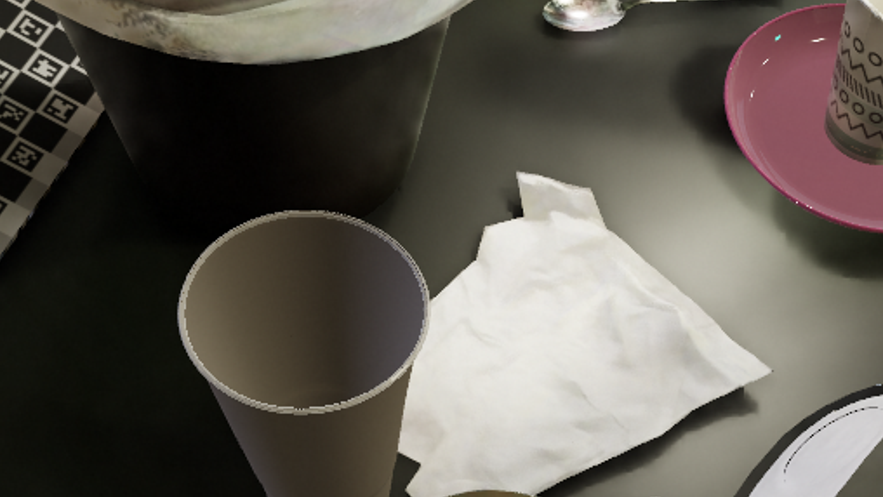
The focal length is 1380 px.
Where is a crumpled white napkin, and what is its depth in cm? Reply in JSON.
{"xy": [496, 379], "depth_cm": 74.3}
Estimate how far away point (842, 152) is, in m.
0.852
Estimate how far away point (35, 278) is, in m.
0.751
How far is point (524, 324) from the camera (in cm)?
76.0
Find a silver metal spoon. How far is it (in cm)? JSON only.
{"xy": [564, 11], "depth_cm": 88.9}
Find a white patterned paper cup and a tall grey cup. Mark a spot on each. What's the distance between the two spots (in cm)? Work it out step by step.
White patterned paper cup: pixel (880, 51), depth ≈ 77.1 cm
Tall grey cup: pixel (289, 402), depth ≈ 67.0 cm
Offset across the image ≈ 36.8 cm
Depth offset = 77.1 - 67.0 = 10.1 cm
Straight-line distance = √(offset across the image² + depth offset²) = √(36.8² + 10.1²) = 38.2 cm
